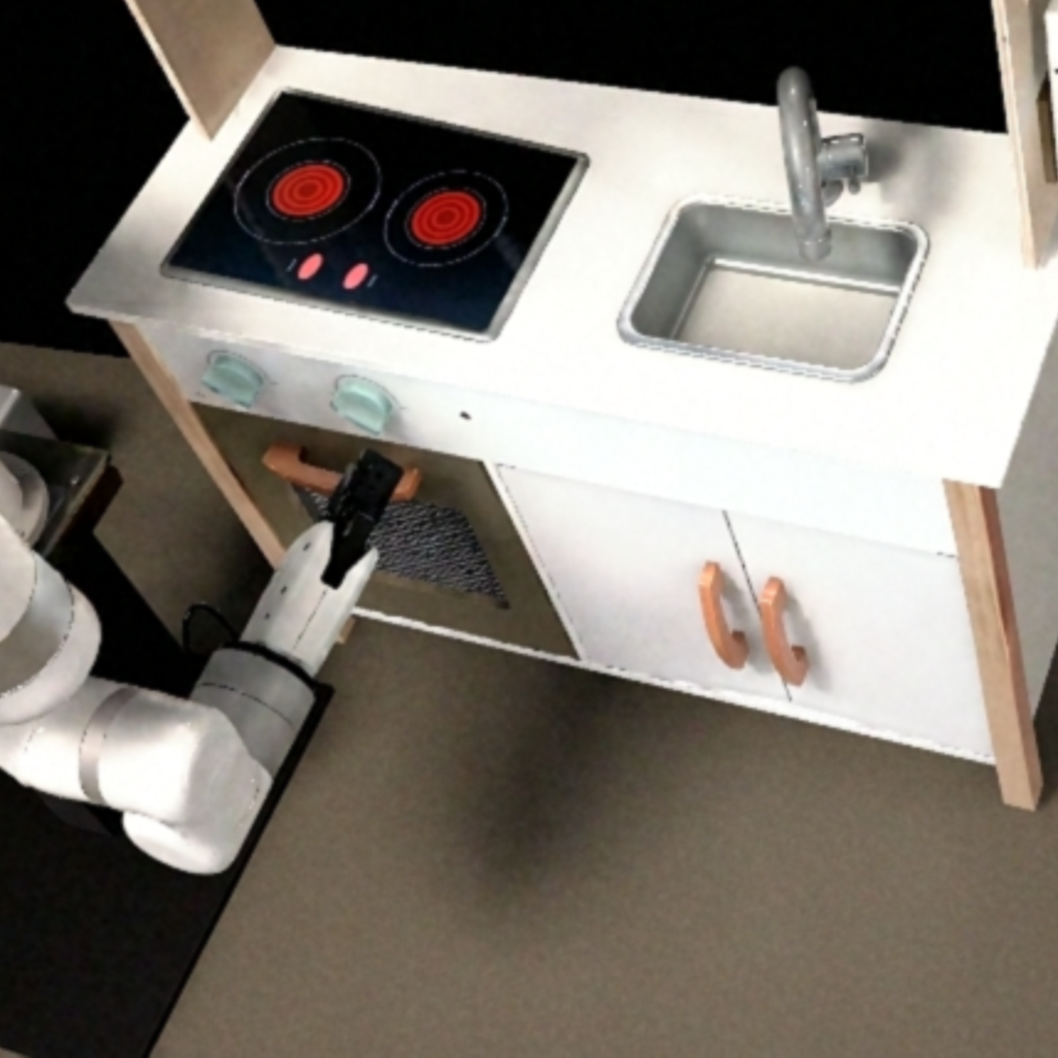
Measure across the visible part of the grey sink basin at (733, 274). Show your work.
Actual span ≈ 19.2 cm
Edges: (643, 262), (907, 308)
Span in pixels = √((907 − 643)² + (308 − 262)²) = 268 px
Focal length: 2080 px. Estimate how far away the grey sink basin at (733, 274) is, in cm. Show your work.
Distance from the camera = focal length × actual span ÷ span in pixels = 2080 × 19.2 ÷ 268 = 149.0 cm
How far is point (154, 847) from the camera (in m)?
1.335
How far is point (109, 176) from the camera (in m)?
2.320
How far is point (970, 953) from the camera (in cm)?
161.3
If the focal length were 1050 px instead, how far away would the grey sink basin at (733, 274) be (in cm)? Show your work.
Distance from the camera = focal length × actual span ÷ span in pixels = 1050 × 19.2 ÷ 268 = 75.2 cm
